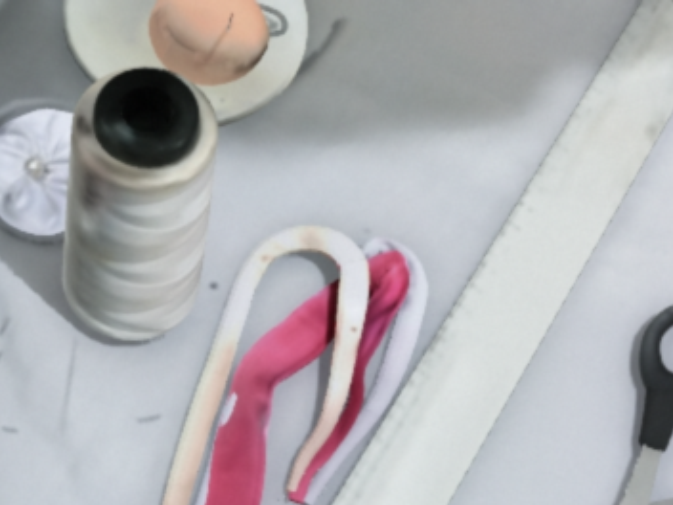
the white thread spool at (144, 119)_width = 44 millimeters
the black handled scissors distance from viewpoint = 525 millimeters
